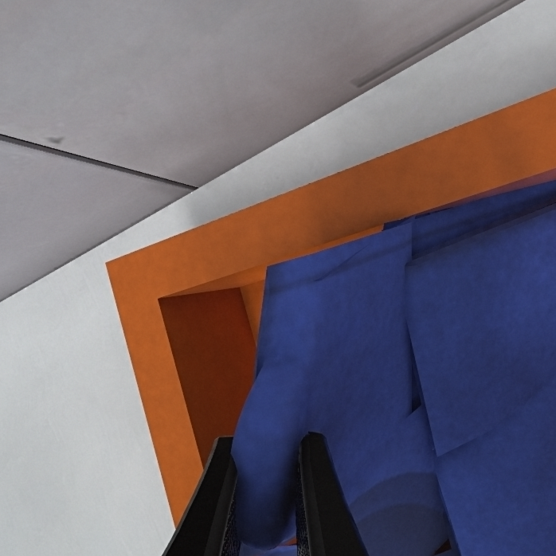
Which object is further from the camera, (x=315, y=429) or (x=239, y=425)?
(x=315, y=429)

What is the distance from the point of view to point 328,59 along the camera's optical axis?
0.188 meters

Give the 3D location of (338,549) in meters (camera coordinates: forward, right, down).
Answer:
(0.070, 0.010, 0.044)

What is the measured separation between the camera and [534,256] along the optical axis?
0.147m

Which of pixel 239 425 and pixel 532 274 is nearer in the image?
pixel 239 425

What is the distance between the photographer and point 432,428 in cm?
15.5

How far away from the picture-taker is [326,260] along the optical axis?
0.374 ft

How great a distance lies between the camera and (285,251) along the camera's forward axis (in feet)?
0.517

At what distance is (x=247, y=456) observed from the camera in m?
0.086

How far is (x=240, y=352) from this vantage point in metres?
0.229

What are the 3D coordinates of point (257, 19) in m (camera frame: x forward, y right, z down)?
(0.148, -0.007, -0.087)

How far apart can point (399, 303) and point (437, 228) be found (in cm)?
3.0

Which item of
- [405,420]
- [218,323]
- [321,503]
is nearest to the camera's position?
[321,503]

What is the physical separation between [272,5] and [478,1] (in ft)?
0.339

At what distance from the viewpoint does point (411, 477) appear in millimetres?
161

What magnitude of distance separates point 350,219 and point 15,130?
122mm

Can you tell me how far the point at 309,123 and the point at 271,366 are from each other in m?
0.181

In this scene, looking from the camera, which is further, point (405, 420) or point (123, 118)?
point (123, 118)

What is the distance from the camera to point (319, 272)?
111 millimetres

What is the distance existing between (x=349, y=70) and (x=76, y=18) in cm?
12.3

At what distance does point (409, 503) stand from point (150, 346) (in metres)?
0.120

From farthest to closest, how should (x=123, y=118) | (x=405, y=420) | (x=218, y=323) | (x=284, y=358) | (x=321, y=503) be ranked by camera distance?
(x=218, y=323) → (x=123, y=118) → (x=405, y=420) → (x=284, y=358) → (x=321, y=503)

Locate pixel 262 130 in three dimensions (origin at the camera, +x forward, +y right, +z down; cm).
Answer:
(22.9, -0.8, -7.7)
